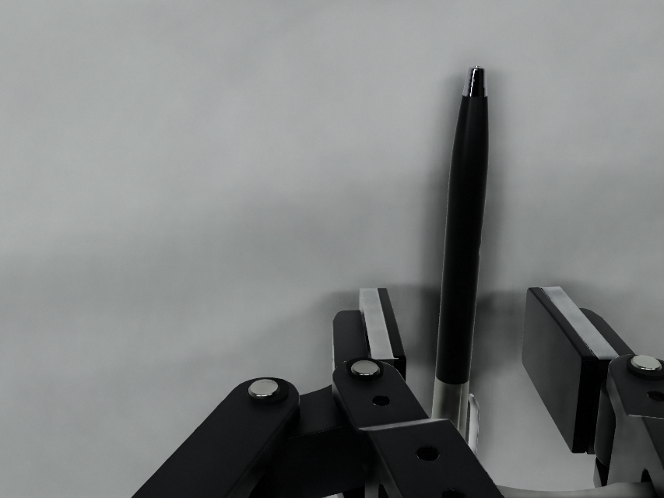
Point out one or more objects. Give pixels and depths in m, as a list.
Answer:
- pen (458, 313): 0.164 m

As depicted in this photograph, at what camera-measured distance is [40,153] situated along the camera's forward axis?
0.158 metres

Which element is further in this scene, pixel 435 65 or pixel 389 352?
pixel 435 65

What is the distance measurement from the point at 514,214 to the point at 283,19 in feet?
0.233

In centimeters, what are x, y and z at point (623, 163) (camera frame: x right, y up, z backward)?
(6.9, 2.0, -16.2)

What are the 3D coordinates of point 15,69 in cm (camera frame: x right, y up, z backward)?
(-7.1, 4.0, -15.2)

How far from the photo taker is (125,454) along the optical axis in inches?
7.38

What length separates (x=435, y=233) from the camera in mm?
167

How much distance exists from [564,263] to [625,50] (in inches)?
2.02

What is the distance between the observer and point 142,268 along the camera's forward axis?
0.553ft

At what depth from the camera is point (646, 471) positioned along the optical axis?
0.098 meters

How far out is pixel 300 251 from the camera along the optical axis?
0.551 ft

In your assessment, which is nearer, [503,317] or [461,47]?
[461,47]

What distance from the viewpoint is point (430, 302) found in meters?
0.173

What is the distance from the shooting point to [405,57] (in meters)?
0.153

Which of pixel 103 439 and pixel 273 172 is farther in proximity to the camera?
pixel 103 439

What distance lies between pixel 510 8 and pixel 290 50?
0.049 m

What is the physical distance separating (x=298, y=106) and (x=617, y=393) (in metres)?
0.089
